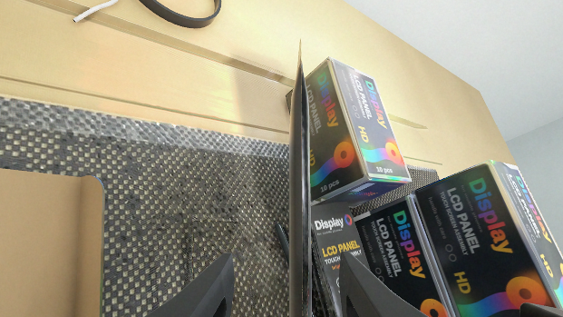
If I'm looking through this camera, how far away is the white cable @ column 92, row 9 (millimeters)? 354
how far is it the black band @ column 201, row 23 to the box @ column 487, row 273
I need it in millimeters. 461
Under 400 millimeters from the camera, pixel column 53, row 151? yes
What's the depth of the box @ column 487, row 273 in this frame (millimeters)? 319
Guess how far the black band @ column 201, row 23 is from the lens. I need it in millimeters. 437
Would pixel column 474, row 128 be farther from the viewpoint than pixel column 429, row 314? yes
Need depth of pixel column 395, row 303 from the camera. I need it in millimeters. 71
